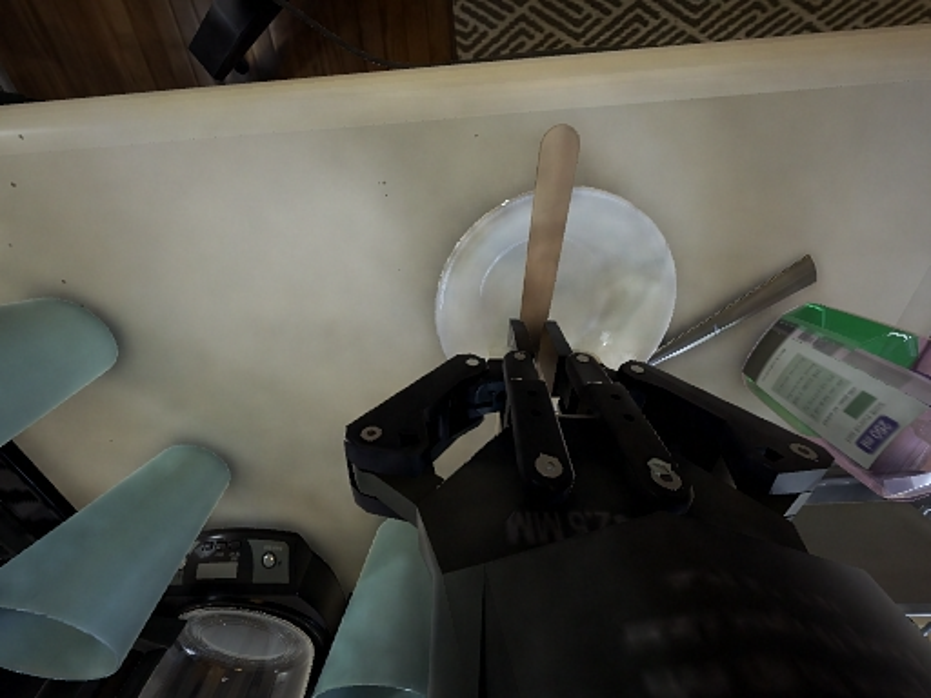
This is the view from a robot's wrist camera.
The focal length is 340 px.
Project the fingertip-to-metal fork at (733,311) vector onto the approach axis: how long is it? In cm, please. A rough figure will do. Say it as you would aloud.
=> five centimetres
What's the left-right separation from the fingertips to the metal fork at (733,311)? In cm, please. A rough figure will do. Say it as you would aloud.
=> right by fourteen centimetres
